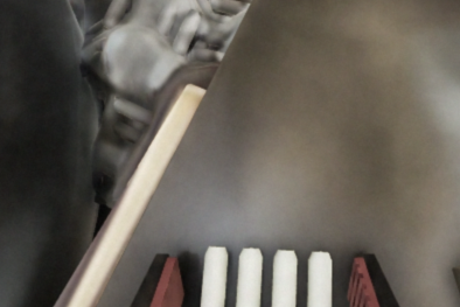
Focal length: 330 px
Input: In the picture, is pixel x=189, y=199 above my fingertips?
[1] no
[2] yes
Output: 2
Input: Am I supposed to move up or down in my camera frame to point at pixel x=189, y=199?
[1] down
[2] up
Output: 2
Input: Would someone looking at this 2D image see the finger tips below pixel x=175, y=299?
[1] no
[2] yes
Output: 1
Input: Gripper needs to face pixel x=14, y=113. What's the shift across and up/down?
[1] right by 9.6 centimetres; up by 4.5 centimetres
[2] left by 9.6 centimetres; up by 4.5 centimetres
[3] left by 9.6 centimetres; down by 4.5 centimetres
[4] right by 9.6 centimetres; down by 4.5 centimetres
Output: 2
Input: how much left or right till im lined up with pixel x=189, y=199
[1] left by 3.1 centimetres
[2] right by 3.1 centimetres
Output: 1
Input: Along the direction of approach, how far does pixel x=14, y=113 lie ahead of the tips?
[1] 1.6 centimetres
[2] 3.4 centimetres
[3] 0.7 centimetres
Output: 2
